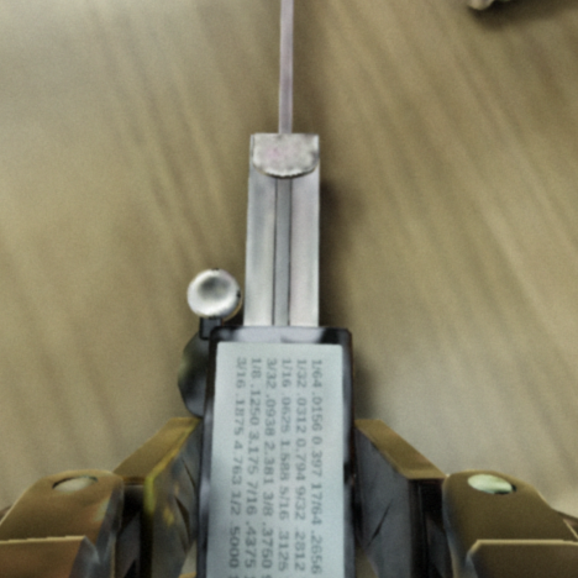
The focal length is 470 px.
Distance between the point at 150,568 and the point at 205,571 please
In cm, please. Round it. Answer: 3
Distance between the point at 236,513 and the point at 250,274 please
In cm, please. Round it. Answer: 5
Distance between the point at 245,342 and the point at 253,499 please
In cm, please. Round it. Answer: 3
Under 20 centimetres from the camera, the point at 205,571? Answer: Yes.
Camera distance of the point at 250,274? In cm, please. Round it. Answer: 10
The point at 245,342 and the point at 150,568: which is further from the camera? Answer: point at 245,342
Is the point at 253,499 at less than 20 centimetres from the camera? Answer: Yes.
